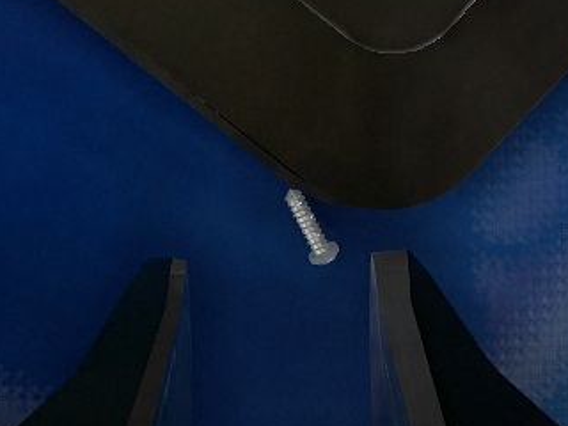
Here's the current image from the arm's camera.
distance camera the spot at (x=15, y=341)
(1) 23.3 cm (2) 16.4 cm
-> (2)
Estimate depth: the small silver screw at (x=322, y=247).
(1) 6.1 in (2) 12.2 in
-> (1)
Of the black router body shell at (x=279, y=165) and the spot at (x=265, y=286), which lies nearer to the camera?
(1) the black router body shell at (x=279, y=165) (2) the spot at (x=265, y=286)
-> (1)
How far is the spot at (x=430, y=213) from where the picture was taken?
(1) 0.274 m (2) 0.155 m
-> (2)
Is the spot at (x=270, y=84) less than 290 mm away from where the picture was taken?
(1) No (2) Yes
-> (2)
